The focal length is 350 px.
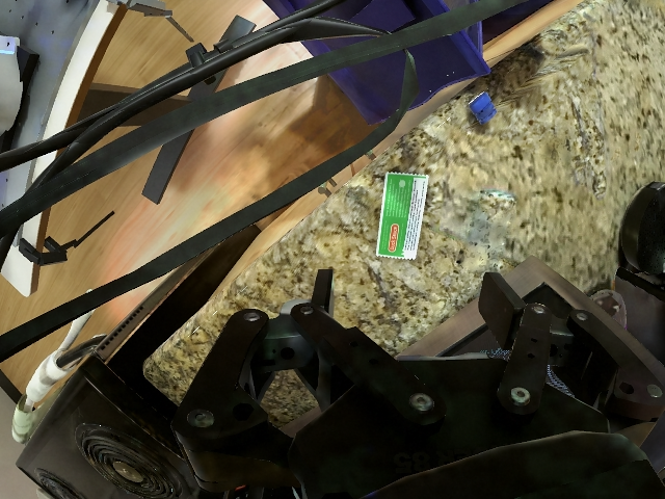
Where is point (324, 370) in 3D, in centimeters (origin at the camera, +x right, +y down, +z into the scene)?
(-0.2, 3.6, 9.9)

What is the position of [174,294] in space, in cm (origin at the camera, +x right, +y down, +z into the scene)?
(-31.4, 8.9, 63.2)

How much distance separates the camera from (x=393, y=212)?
0.342 metres

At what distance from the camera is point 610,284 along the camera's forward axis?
1.210 ft

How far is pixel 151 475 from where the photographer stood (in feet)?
1.418

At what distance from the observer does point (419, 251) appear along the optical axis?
0.361m

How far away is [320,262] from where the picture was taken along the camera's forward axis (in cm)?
36.8

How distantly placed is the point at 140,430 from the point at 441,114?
56.7 cm

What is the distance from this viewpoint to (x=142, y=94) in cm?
6.8

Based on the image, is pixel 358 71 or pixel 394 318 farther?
pixel 394 318

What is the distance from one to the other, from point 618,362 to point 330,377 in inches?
3.66

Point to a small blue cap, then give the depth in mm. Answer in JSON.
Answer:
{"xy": [478, 106], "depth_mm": 288}

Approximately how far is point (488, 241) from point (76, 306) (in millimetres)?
380

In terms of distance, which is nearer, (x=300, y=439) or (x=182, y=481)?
(x=300, y=439)

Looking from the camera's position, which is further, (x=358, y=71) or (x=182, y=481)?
(x=182, y=481)

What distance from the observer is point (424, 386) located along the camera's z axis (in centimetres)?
7.7

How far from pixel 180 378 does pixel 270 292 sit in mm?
205

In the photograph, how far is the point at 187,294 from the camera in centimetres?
66.8
